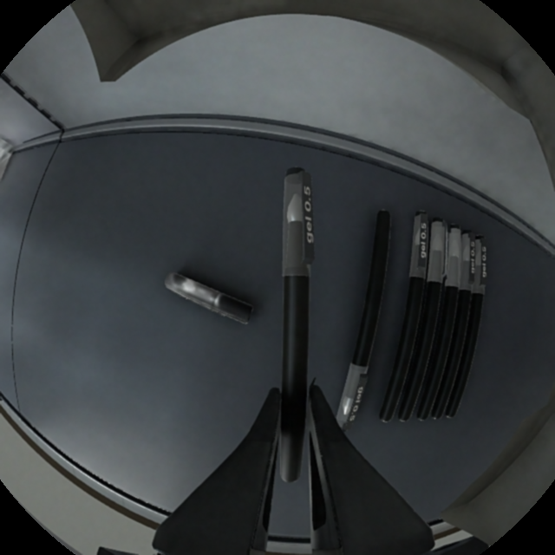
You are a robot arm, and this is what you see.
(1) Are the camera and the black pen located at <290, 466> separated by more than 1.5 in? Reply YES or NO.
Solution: YES
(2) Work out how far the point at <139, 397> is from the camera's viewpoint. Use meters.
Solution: It's about 0.136 m away.
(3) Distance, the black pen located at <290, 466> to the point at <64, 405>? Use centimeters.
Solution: Approximately 21.4 cm.
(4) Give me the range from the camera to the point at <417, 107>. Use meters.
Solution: Looks like 0.101 m.
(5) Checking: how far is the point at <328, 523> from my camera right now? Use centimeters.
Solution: It's 3.3 cm away.
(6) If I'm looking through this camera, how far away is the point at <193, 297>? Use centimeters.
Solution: Maybe 13.2 cm.
